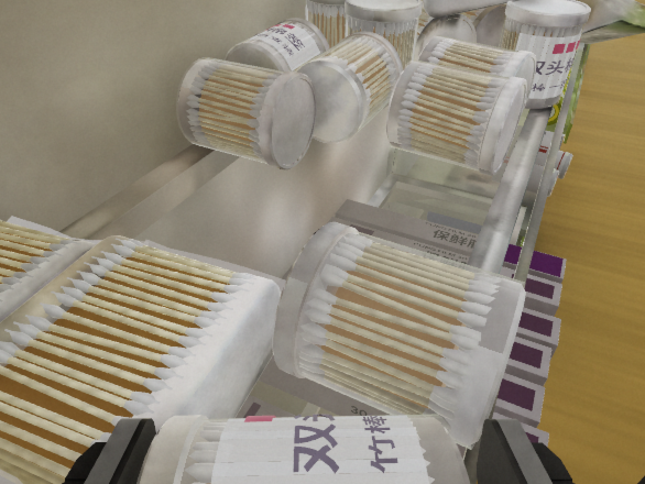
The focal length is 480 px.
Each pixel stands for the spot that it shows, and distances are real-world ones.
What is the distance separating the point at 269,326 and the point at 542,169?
2.734 feet

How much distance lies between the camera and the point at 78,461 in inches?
4.14

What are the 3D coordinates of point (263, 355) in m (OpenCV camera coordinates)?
(-0.023, 0.044, 0.183)

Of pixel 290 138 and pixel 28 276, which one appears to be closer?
pixel 28 276

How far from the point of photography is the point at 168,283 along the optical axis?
0.18 m

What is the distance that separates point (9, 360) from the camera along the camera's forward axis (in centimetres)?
14.8

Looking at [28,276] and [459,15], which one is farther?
[459,15]

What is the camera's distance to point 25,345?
0.15 m

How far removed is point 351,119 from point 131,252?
183 millimetres

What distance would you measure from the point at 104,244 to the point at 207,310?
0.186 ft

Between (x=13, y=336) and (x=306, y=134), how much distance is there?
21.4 centimetres

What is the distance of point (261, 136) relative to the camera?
0.28 m

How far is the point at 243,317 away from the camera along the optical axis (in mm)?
162

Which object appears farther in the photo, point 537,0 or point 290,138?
point 537,0

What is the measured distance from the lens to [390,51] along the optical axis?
0.35m

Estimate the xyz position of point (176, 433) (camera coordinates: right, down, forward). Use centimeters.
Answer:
(-3.4, 4.5, 11.1)

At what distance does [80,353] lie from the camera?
15.4 cm
